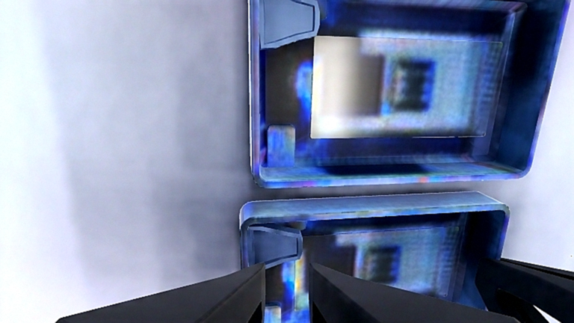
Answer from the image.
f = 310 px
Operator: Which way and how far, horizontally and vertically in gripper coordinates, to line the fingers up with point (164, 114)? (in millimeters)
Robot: You'd move 46 millimeters to the left and 58 millimeters up.
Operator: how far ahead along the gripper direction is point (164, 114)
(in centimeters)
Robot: Point (164, 114) is 1.6 centimeters ahead.
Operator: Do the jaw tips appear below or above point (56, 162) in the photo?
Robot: In the photo, the jaw tips are below point (56, 162).
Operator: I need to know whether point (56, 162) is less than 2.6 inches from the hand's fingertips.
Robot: No
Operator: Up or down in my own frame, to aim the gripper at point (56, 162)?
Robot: To aim directly at point (56, 162), the end effector must shift, in its own frame, up.
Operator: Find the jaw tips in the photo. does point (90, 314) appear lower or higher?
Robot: Point (90, 314) is lower in the photo.
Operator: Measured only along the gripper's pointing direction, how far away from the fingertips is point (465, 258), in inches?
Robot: 1.6 inches ahead.
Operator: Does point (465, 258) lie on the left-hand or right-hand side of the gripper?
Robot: Looks like right.
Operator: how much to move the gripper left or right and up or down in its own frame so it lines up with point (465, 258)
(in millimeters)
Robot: The in-plane displacement from the gripper axis to point (465, 258) amounts to 87 millimeters to the right and 11 millimeters down.
